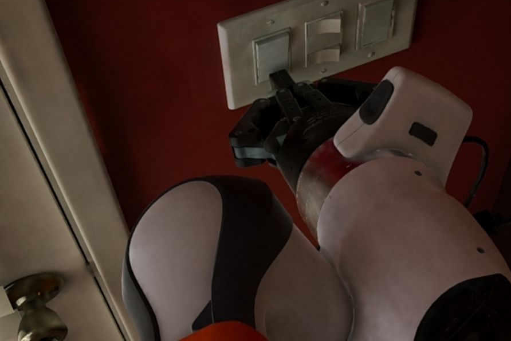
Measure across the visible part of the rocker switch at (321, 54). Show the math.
Actual span ≈ 2.7 cm
Edge pixels: (308, 57), (339, 52)
Span in pixels = √((339 − 308)² + (57 − 52)²) = 31 px
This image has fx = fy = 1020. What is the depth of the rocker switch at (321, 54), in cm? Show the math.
Depth = focal length × actual span ÷ span in pixels = 1020 × 2.7 ÷ 31 = 88.8 cm
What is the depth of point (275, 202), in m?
0.548
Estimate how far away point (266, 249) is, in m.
0.523
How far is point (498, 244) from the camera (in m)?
1.242
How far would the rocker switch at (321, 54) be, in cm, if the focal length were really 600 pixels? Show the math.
Depth = focal length × actual span ÷ span in pixels = 600 × 2.7 ÷ 31 = 52.3 cm
